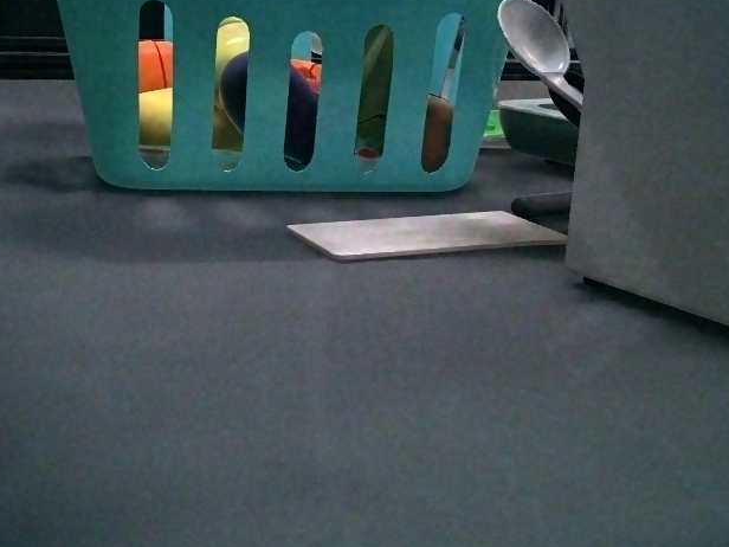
<question>depth from camera for the toy spoon seen at (544, 55)
Answer in centimeters. Answer in JSON.</question>
<answer>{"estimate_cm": 40.5}</answer>
<question>Which is closer to the camera if you compare the teal basket seen at (423, 56) and the point at (496, 517)? Answer in JSON.</question>
<answer>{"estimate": "point at (496, 517)"}</answer>
<question>Find the distance between the toy cleaver seen at (389, 244) and the camera. Answer in centimeters. Answer in JSON.</question>
<answer>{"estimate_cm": 41.9}</answer>
<question>Compared with the point at (27, 348), is the point at (202, 4) closer to the camera? Answer in JSON.</question>
<answer>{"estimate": false}</answer>
<question>Guess how far the point at (157, 400) is from the lens. Answer in centimeters. Answer in JSON.</question>
<answer>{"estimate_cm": 27.0}</answer>
